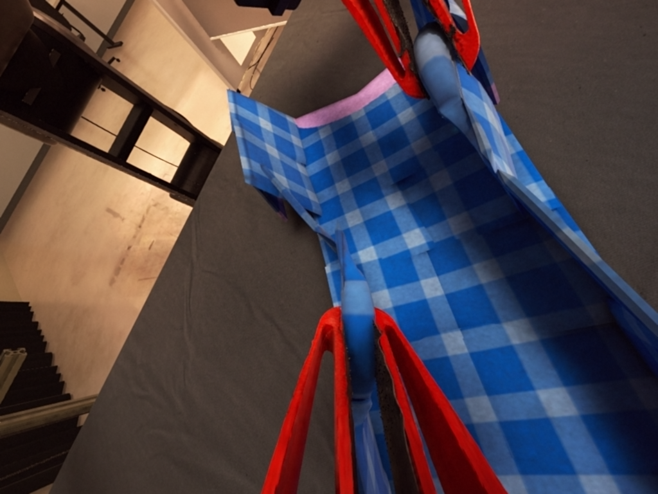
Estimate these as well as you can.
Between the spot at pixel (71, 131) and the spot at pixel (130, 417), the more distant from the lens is the spot at pixel (71, 131).
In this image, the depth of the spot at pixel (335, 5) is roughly 12 inches.
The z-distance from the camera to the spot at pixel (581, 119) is 7 inches.
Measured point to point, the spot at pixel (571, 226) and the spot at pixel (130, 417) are 18 inches apart.
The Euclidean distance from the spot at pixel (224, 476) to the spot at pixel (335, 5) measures 22 inches.
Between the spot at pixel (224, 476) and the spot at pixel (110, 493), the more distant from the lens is the spot at pixel (110, 493).
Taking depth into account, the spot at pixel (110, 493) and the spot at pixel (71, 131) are 23 inches apart.
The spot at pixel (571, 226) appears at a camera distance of 5 inches.
